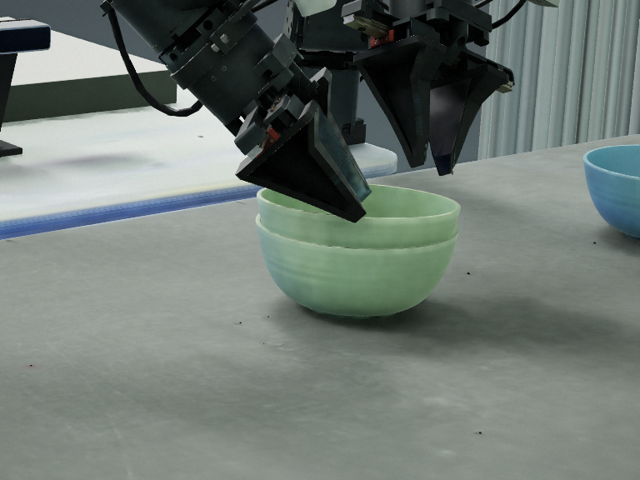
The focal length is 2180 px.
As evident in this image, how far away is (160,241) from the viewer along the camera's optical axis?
5.170 feet

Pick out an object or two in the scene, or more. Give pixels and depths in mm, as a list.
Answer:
- green bowl [303,280]: 1381 mm

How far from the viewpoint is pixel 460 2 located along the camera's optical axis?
4.785ft

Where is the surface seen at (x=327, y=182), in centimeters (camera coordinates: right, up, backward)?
(0.4, 3.5, -132.6)

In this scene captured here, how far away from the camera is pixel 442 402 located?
1.25 metres

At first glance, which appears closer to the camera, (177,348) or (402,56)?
(177,348)

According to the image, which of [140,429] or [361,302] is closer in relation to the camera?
[140,429]

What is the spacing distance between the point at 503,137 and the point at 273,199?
1.68 metres

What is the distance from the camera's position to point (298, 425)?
1202 mm

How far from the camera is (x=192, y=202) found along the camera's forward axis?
174.1 cm

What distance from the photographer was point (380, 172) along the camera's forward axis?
1881mm

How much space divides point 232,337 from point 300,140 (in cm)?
13.5

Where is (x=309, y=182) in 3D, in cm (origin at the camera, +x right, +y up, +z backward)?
(-0.6, 3.5, -132.6)

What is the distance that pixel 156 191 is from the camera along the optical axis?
173.1cm

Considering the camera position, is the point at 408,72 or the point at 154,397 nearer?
the point at 154,397

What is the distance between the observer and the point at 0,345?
1317 millimetres

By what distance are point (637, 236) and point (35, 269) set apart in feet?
1.50

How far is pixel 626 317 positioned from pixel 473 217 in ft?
0.90
